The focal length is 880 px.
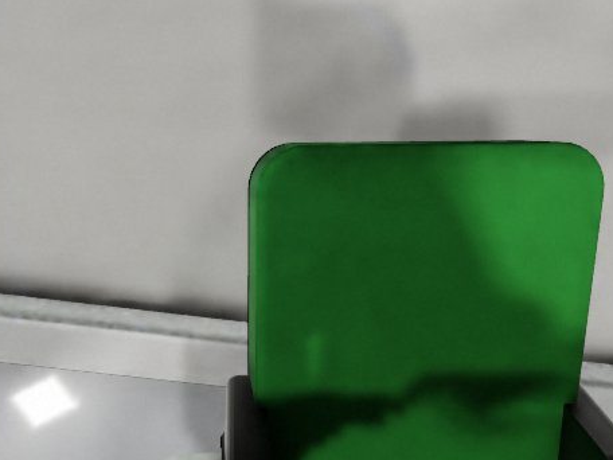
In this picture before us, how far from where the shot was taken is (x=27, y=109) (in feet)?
0.717

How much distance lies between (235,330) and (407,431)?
3.31 inches

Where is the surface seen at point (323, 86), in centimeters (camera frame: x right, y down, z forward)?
(0.4, -3.5, 22.2)

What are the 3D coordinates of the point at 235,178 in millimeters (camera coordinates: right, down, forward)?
(-18, -13, 226)

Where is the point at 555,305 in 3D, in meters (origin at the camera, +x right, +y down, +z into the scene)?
(0.042, 0.013, 0.147)

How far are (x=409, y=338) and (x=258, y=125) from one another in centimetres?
9.3

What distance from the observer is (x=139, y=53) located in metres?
0.217

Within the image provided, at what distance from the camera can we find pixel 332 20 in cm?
21.8

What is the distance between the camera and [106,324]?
22.0 cm

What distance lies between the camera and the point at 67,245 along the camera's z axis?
0.227 meters

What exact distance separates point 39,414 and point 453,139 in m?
0.129

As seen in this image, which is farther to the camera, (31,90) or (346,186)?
(31,90)

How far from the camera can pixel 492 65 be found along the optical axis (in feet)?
0.734

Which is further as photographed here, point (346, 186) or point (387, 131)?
point (387, 131)

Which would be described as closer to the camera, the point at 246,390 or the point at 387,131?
the point at 246,390

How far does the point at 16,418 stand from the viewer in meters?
0.227

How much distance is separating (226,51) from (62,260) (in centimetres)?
6.8

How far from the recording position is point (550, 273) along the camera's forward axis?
0.146 meters

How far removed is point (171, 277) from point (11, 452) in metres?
0.063

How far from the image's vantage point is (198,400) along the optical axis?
0.229 meters

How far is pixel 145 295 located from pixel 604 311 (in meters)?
0.125
